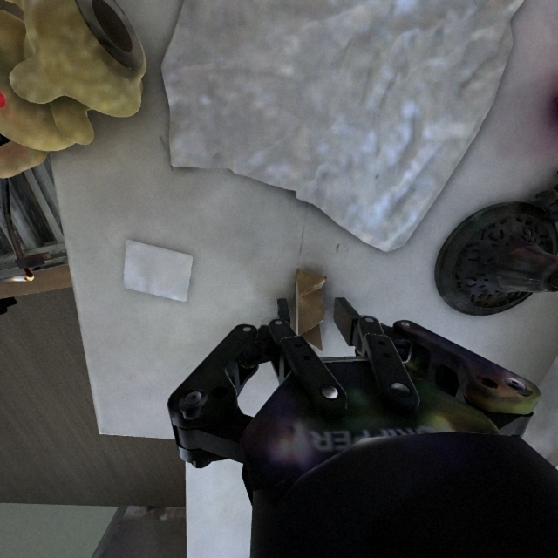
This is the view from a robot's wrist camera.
**Question:** Camera-to-white rectangular tile range? Answer in cm.
**Answer:** 17.1 centimeters.

**Question:** Lateral shift needed to align the end effector with the white rectangular tile? Answer in cm.
**Answer:** 11.1 centimeters left.

**Question:** Check the wrist cam and decide if the hand goes up or down to aim at the white rectangular tile.
**Answer:** Up.

**Question:** what's the side-to-side gap from the fingers to pixel 518,12
Answer in cm.
**Answer:** 11.9 centimeters right.

**Question:** the move, not forward, that aims the claw at pixel 391,320? Answer in cm.
**Answer:** 7.6 centimeters right, 1.7 centimeters down.

**Question:** Up or down, in the image from the gripper's camera, to point the fingers at pixel 518,12?
**Answer:** Up.

